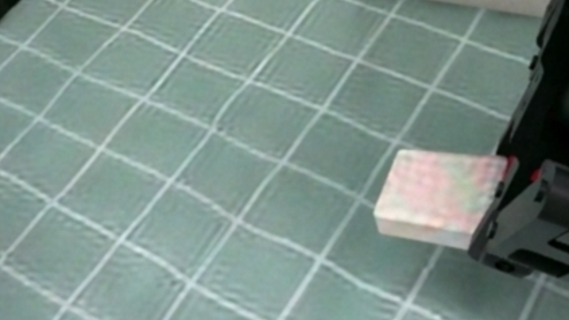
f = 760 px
Depth comparison of point (544,238) and point (498,253): the farther is point (498,253).
Seen from the camera, point (542,138) lies at a depth of 19.3 cm.
The camera sees point (537,15) at a depth of 42.0 cm.
A straight line from point (542,138) to point (472,196) would be 7.3 cm long.
Point (472,196) is at a depth of 26.4 cm.
Point (482,236) sits 24.0 cm from the camera.
The estimated depth of point (483,7) from the camera is 43.1 cm.
